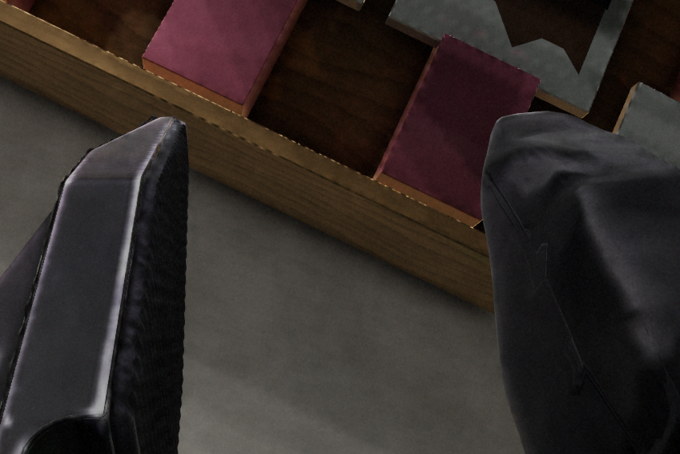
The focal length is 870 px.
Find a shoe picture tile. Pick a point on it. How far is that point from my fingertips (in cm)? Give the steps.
Where the fingertips would meet: at (326, 152), depth ≈ 10.4 cm
Shoe picture tile: at (501, 35), depth ≈ 18.1 cm
Ahead = object depth - fingertip depth = 18.1 - 10.4 = 7.7 cm
Right of the fingertips ≈ 3.9 cm
Down from the fingertips ≈ -3.1 cm
Straight-line distance = sqrt(ahead^2 + right^2 + down^2) = sqrt(7.7^2 + 3.9^2 + (-3.1)^2) = 9.2 cm
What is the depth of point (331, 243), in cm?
18.6
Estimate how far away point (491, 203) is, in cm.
9.1
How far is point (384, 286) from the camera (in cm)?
18.5
